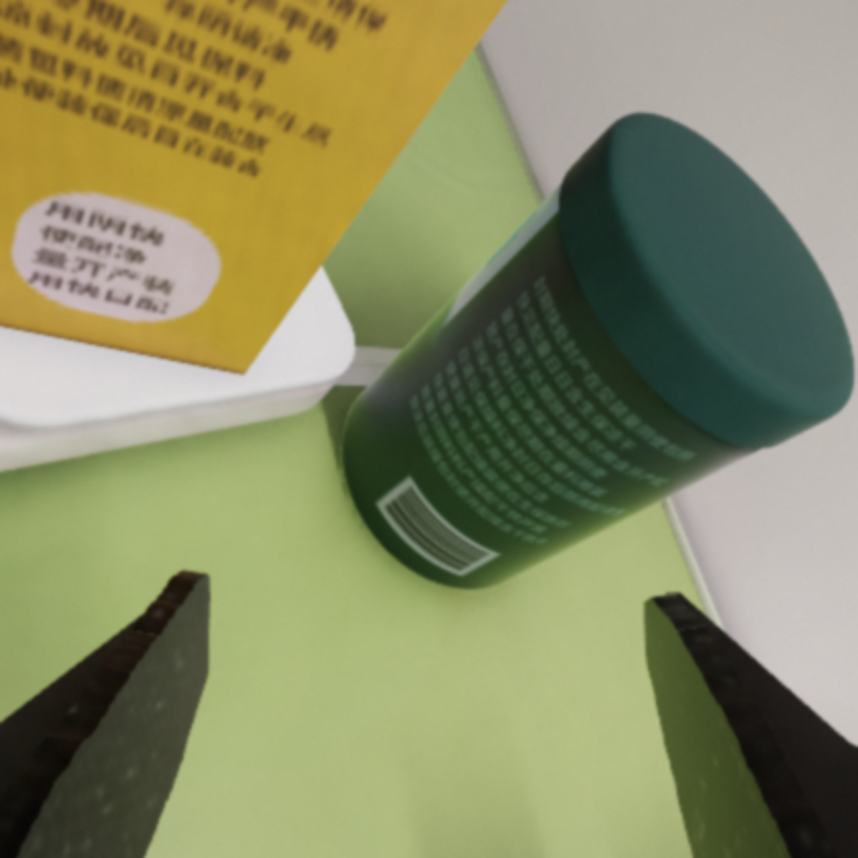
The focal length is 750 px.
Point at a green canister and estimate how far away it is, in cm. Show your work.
Position in the image: (698, 308)
Endpoints: (596, 141), (811, 428)
Apparent size = √((811 − 596)² + (428 − 141)²) = 359 px
Physical size ≈ 9.4 cm
Distance = focal length × physical size ÷ apparent size = 750 × 9.4 ÷ 359 = 19.6 cm
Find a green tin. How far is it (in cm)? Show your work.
Position in the image: (458, 452)
Endpoints: (433, 317), (597, 534)
Apparent size = √((597 − 433)² + (534 − 317)²) = 272 px
Physical size ≈ 9.2 cm
Distance = focal length × physical size ÷ apparent size = 750 × 9.2 ÷ 272 = 25.4 cm
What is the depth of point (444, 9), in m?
0.145
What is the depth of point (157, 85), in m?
0.150
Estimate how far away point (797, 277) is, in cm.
23.1
